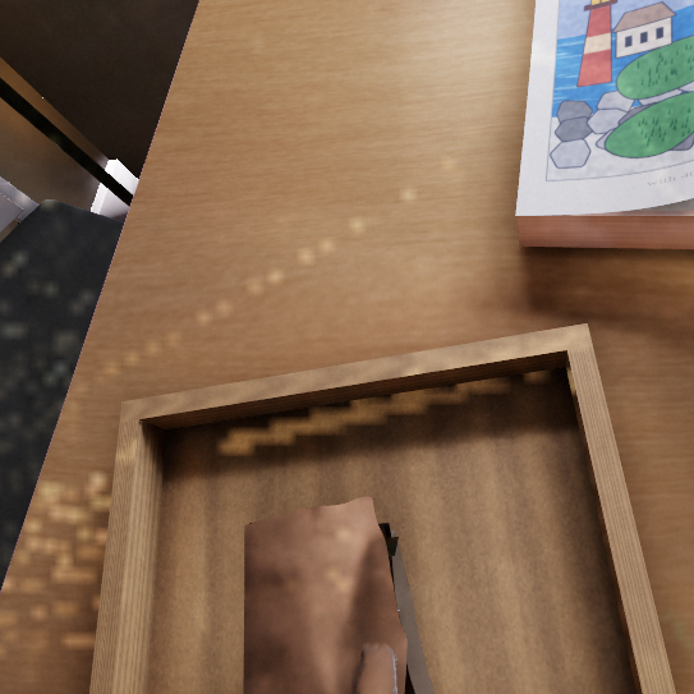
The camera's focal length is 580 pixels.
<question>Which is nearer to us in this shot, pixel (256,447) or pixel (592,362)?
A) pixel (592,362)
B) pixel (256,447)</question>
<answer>A</answer>
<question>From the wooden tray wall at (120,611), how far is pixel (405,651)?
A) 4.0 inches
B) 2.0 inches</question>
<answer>A</answer>
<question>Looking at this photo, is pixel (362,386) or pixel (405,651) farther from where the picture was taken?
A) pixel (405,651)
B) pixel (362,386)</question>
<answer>B</answer>
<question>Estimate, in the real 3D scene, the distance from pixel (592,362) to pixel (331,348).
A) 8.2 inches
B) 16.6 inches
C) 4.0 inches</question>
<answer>C</answer>
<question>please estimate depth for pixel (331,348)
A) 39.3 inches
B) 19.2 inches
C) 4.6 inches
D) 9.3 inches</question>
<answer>D</answer>
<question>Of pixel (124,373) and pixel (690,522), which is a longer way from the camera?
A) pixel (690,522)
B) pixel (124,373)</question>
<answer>B</answer>
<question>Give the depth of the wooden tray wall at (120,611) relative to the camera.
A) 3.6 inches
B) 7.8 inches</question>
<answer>B</answer>
